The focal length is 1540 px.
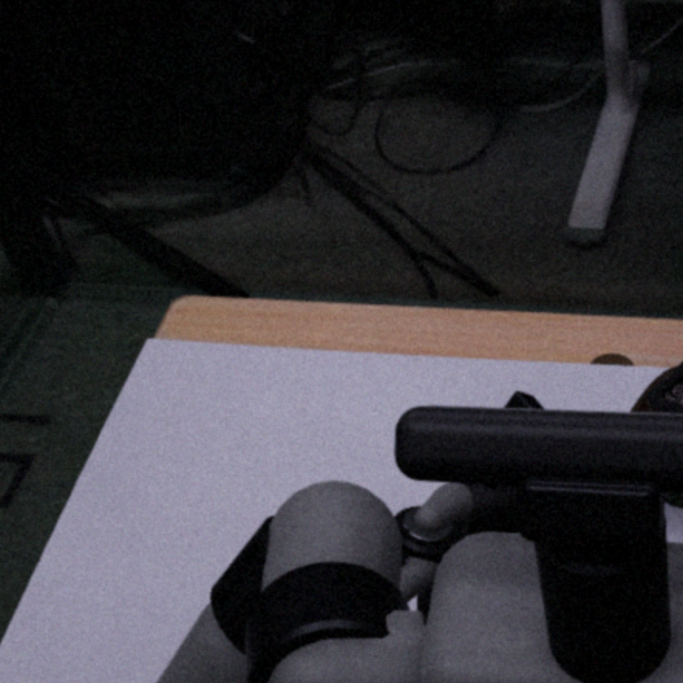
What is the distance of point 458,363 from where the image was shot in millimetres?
1719

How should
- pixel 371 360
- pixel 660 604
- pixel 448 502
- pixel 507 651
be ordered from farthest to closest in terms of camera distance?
pixel 371 360
pixel 448 502
pixel 507 651
pixel 660 604

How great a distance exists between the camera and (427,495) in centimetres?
158.9

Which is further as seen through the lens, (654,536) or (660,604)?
(660,604)

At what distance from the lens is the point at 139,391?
5.824 ft

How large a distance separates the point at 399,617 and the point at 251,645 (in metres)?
0.083

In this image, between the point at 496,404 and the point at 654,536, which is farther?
the point at 496,404

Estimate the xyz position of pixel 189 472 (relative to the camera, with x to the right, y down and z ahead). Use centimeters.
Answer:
(-16.5, 14.2, 167.2)

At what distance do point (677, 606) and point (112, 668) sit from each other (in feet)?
2.823

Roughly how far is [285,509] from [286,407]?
79.8 centimetres

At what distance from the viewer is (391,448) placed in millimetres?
1645

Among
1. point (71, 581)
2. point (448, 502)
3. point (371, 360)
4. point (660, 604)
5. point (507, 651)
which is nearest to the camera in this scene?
point (660, 604)

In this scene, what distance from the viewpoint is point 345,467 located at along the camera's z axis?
1638 mm

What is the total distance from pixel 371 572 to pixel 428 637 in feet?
0.254

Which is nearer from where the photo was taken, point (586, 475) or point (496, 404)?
point (586, 475)

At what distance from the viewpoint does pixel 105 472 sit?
5.549ft

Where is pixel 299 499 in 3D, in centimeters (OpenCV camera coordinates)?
(-2.5, 9.5, 91.9)

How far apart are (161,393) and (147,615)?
31.4 centimetres

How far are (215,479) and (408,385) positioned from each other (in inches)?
9.40

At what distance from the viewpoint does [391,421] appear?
5.494 ft

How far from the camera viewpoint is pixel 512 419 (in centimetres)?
67.6

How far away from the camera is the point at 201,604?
1.538 metres

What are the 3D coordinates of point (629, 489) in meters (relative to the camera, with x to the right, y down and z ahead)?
(0.122, 0.063, 0.652)
